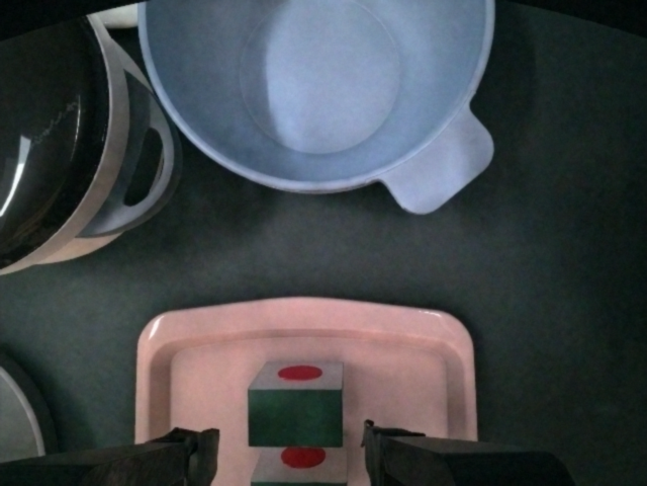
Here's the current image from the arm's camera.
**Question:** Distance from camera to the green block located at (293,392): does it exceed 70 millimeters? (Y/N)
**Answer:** Y

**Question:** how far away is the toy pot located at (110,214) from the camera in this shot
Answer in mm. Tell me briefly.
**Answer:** 140 millimeters from the camera.

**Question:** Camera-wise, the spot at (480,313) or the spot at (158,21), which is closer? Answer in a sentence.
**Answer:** That would be the spot at (158,21).

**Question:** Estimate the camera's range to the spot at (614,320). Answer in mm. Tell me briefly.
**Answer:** Depth: 181 millimeters.

